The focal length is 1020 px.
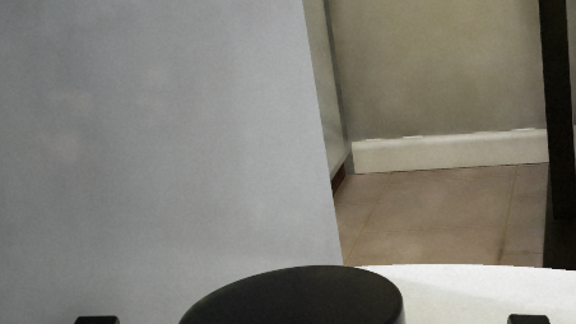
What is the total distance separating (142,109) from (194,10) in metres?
0.051

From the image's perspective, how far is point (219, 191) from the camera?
0.317 meters

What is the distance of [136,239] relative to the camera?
0.261 m

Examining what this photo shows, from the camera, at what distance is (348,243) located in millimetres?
2097

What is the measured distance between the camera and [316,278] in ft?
0.676

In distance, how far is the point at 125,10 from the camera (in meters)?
0.265

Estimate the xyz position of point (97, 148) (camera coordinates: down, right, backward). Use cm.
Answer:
(-0.3, -4.5, -24.5)

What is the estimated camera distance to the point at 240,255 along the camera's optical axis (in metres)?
0.330

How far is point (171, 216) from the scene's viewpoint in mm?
282

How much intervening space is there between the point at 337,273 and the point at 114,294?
0.066m

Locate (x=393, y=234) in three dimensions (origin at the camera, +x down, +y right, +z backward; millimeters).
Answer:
(150, 219, -2105)

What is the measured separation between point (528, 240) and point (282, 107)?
1655mm

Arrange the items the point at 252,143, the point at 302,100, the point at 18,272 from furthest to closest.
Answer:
the point at 302,100 → the point at 252,143 → the point at 18,272

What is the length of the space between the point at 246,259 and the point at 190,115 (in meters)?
0.060

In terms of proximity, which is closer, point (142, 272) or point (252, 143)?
point (142, 272)

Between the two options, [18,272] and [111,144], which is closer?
[18,272]

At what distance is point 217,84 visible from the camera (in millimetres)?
322

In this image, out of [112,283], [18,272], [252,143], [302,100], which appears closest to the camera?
[18,272]

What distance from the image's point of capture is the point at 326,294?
0.650 ft

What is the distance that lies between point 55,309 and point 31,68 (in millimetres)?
52

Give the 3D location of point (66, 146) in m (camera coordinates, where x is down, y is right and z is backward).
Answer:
(-0.003, -0.049, -0.232)

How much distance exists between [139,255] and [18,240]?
0.055 m
